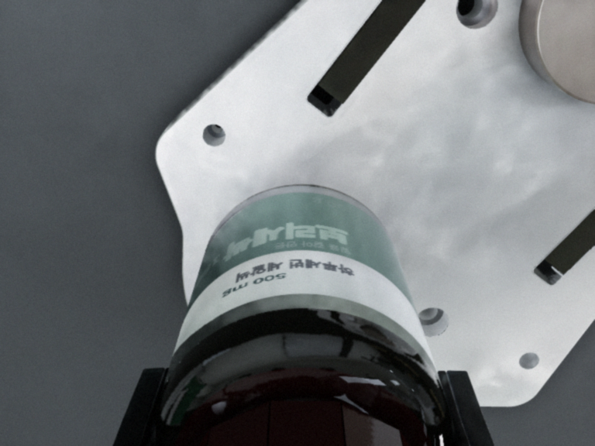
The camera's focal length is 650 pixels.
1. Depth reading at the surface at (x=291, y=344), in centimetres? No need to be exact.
I'd say 12 centimeters.
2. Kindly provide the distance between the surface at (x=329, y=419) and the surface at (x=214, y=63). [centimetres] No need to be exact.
I'd say 17 centimeters.
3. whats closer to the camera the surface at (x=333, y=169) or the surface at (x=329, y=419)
The surface at (x=329, y=419).
